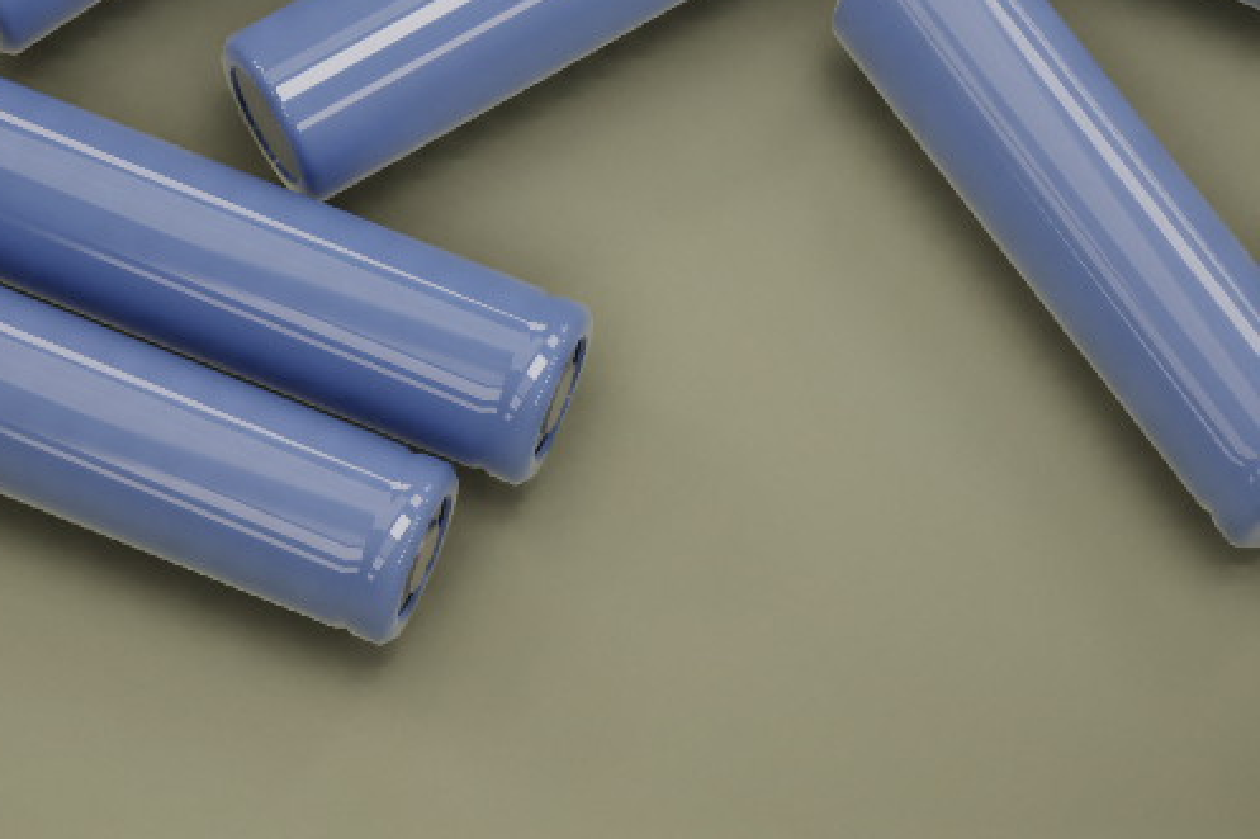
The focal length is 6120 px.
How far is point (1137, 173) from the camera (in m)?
0.569
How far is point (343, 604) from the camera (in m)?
0.558
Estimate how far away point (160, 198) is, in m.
0.567
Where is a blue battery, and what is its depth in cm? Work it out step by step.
Location: (285, 465)
Edges: (64, 519), (136, 339)
Size in pixels = √((136 − 64)² + (519 − 339)²) = 194 px
Real size ≈ 1.8 cm
Depth = focal length × real size ÷ size in pixels = 6120 × 1.8 ÷ 194 = 56.8 cm
